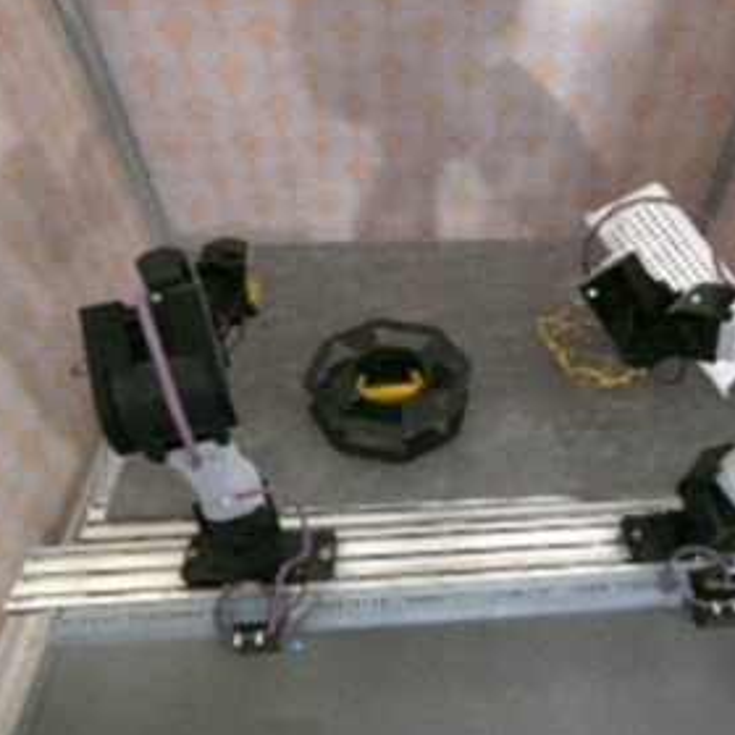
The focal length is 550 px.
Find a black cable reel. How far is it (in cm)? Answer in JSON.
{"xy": [389, 363], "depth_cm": 95.6}
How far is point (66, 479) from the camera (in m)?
0.848
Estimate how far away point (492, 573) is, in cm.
76.0
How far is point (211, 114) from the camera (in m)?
1.037
